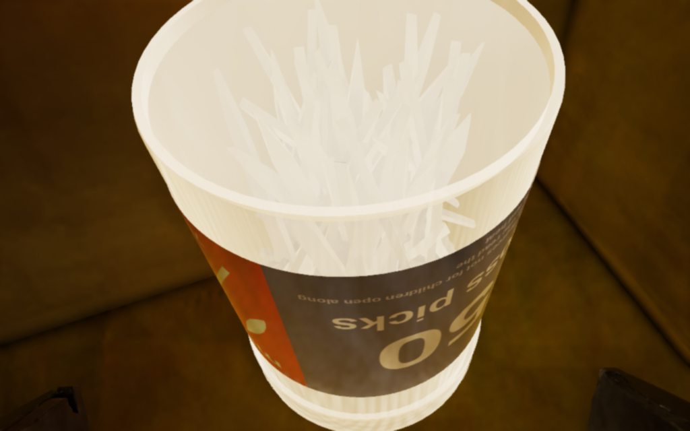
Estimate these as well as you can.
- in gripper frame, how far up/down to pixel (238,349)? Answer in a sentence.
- The gripper's vertical error to pixel (238,349), expressed in its own frame, is 0.025 m down.
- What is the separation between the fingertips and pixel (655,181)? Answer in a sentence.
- From the end effector fingertips to pixel (655,181) it is 0.093 m.
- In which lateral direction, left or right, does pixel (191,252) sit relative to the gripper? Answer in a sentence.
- Relative to the end effector, pixel (191,252) falls on the left.
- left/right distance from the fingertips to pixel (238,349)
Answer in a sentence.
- The off-center distance of pixel (238,349) from the gripper centerline is 0.027 m to the left.
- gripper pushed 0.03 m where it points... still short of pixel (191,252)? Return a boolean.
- true
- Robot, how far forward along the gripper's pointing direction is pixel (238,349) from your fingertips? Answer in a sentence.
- Along the tool axis, pixel (238,349) sits beyond the tool tip by 0.047 m.
